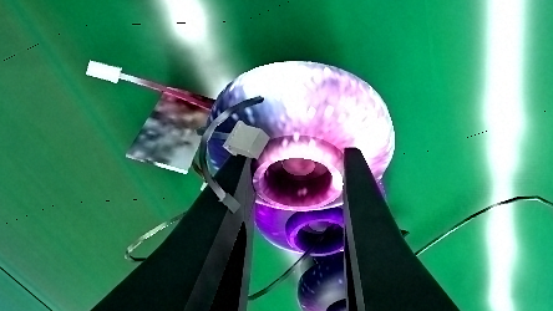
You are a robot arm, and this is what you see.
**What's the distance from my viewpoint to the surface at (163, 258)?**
7.7 centimetres

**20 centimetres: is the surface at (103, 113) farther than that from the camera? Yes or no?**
No

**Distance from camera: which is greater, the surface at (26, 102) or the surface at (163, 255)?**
The surface at (26, 102)

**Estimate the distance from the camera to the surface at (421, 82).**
13.9 centimetres

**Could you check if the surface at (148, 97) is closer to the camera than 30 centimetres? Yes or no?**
Yes

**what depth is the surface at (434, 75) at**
13.7 centimetres

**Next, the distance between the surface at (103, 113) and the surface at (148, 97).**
1.4 centimetres

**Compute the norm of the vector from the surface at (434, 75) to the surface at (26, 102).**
10.9 centimetres

